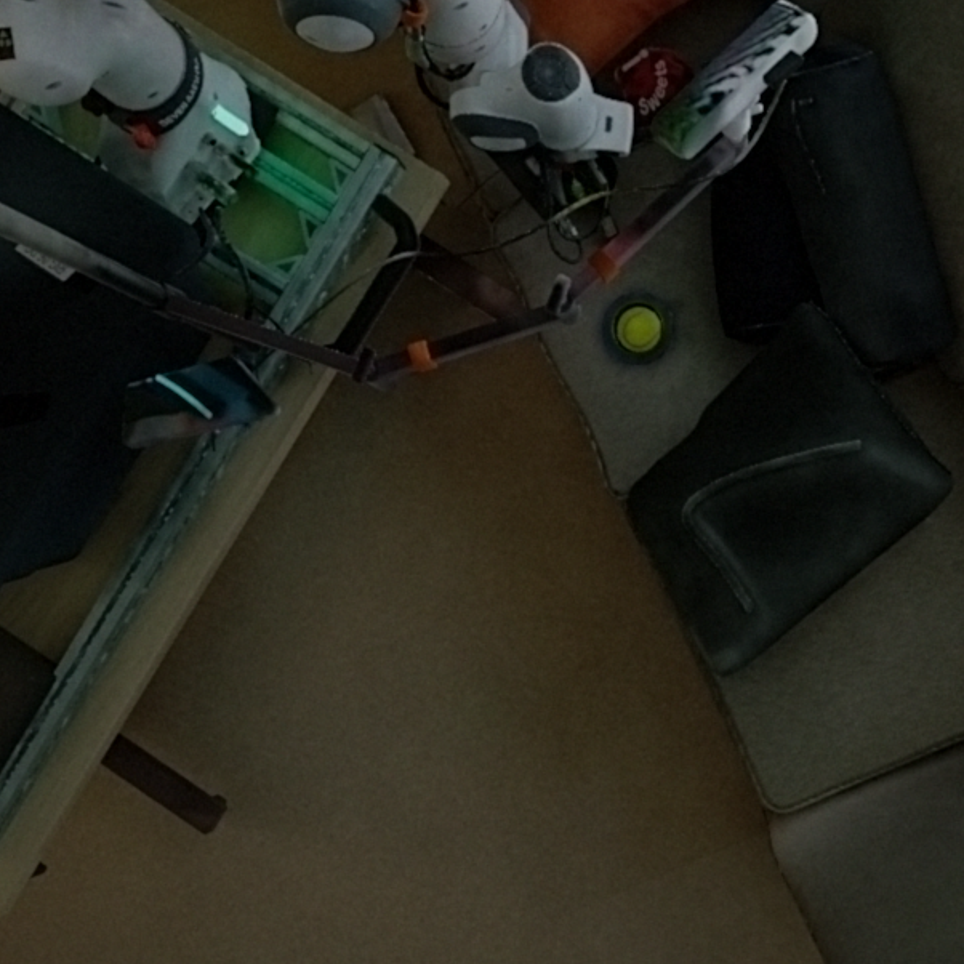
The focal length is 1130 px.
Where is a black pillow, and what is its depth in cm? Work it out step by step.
Position in the image: (831, 441)
Edges: (660, 577), (885, 392)
Span in the image = √((885 - 660)² + (577 - 392)²) = 291 px
Actual span ≈ 40.5 cm
Distance from the camera = focal length × actual span / span in the image = 1130 × 40.5 / 291 = 157.3 cm
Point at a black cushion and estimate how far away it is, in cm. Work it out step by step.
Position in the image: (828, 154)
Edges: (799, 226), (917, 187)
Span in the image = √((917 - 799)² + (226 - 187)²) = 124 px
Actual span ≈ 16.1 cm
Distance from the camera = focal length × actual span / span in the image = 1130 × 16.1 / 124 = 146.7 cm
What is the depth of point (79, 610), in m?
1.53
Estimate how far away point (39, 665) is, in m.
1.49
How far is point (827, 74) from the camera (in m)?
1.44
